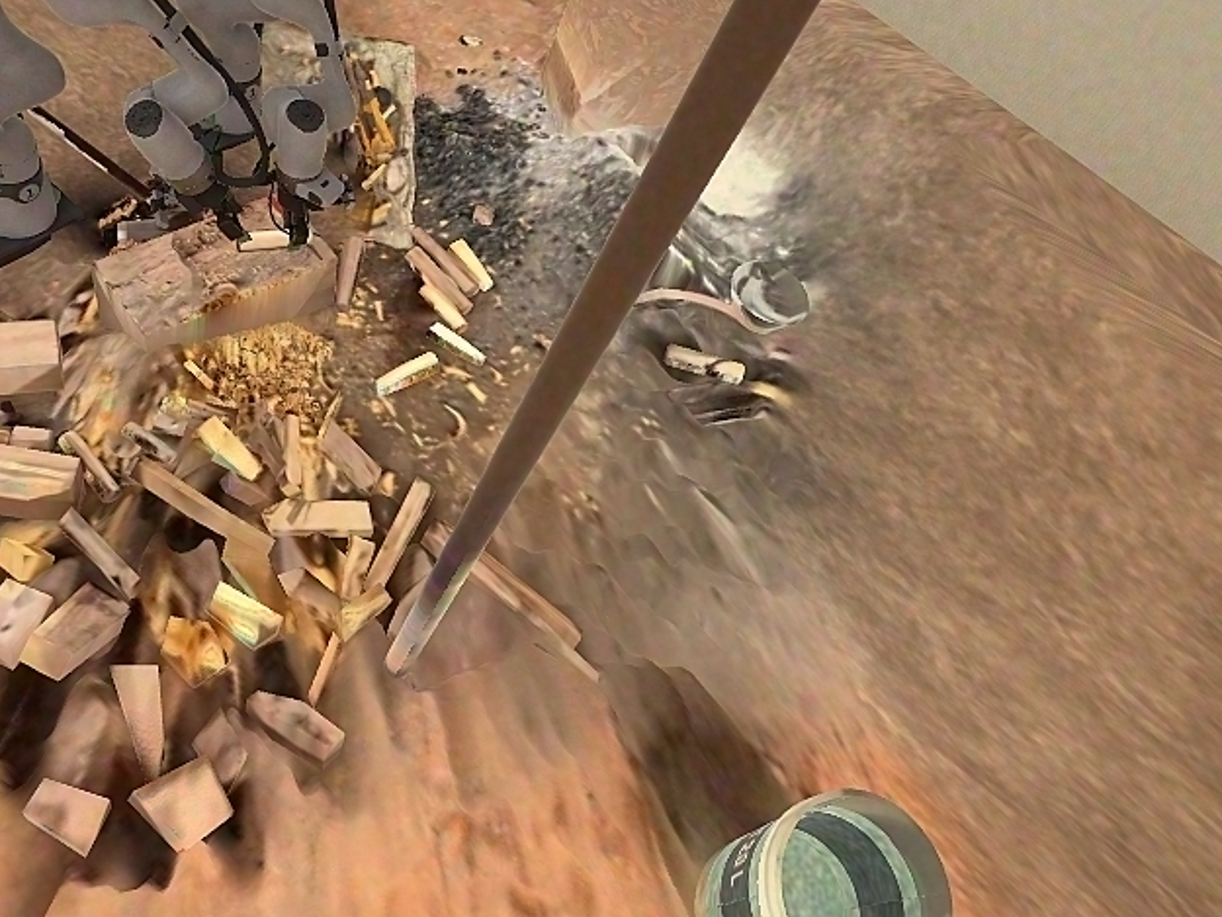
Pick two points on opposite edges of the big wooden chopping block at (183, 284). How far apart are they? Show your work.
Actual span: about 48.3 cm
Opposite edges: (98, 304), (332, 251)
Apparent span = sqrt((332 - 98)^2 + (304 - 251)^2) = 240 px
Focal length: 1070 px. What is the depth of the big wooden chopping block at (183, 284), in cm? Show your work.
Distance from the camera = focal length * actual span / apparent span = 1070 * 48.3 / 240 = 215.3 cm
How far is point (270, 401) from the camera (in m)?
2.181
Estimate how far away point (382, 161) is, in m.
2.666
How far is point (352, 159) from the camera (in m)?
2.629
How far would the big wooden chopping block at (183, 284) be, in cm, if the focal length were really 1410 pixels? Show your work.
Distance from the camera = focal length * actual span / apparent span = 1410 * 48.3 / 240 = 283.8 cm
